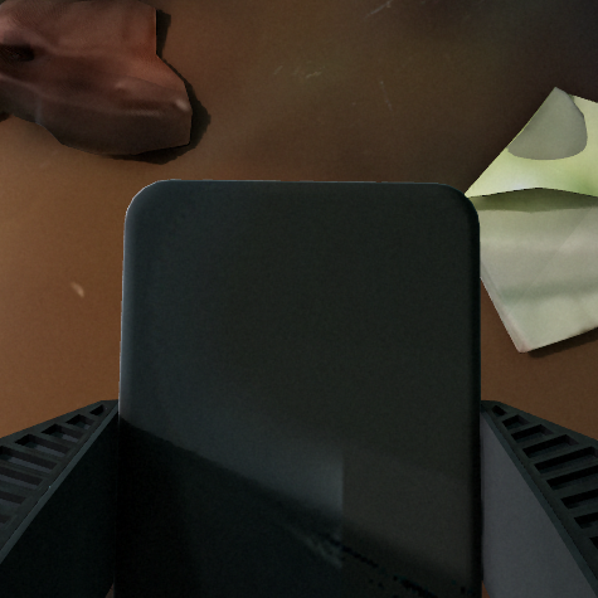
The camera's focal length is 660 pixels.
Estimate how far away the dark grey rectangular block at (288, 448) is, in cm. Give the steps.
True size ≈ 6.0 cm
Endpoints: (117, 448), (480, 448)
Size in pixels = 480 - 117 = 363 px
Distance = focal length · true size / size in pixels = 660 · 6.0 / 363 = 10.9 cm
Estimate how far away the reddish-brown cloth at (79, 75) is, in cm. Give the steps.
True size ≈ 6.8 cm
Endpoints: (77, 2), (82, 150)
Size in pixels = √((82 - 77)² + (150 - 2)²) = 148 px
Distance = focal length · true size / size in pixels = 660 · 6.8 / 148 = 30.3 cm
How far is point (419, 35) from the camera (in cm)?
28.2
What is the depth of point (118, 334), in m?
0.278
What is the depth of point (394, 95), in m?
0.280
